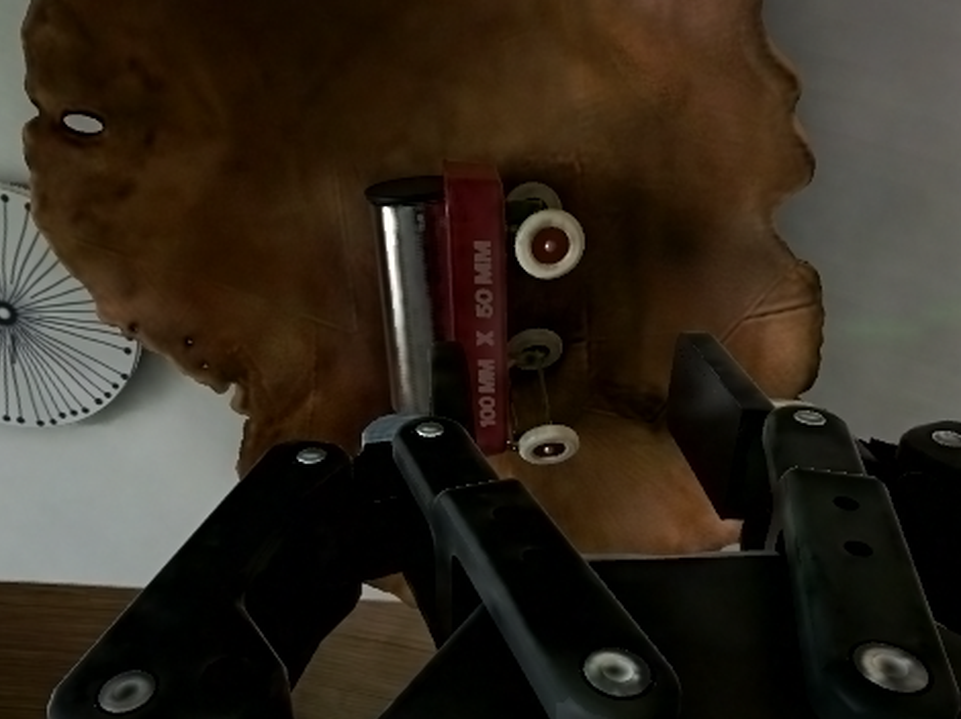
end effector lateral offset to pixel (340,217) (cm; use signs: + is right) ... -6.0
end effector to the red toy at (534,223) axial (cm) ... 8.9
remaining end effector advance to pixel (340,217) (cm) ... 13.3
